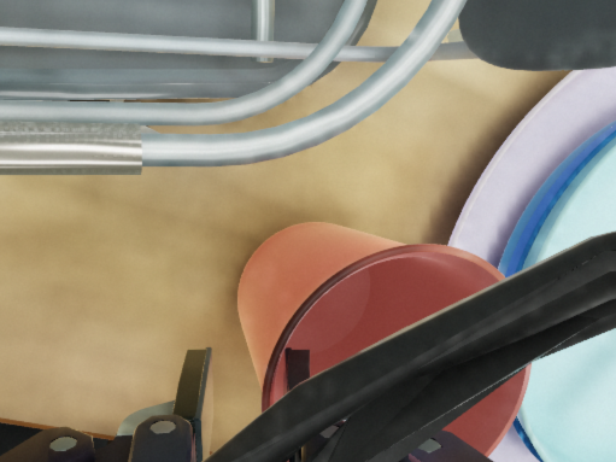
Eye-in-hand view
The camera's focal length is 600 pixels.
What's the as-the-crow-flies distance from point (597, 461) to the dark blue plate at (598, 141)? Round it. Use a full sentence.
The real-world distance between point (597, 461) and the dark blue plate at (598, 141) is approximately 0.15 metres.
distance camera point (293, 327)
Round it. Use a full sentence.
The scene depth at point (293, 327) is 0.15 metres.
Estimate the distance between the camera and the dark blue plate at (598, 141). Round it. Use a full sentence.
The scene depth at the dark blue plate at (598, 141) is 0.24 metres.
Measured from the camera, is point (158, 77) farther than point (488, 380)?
yes
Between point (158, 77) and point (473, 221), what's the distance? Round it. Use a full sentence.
As the crow flies, point (158, 77) to point (473, 221) is 0.14 metres.
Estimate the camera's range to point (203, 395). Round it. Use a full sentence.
The camera is separated from point (203, 395) by 0.14 metres.
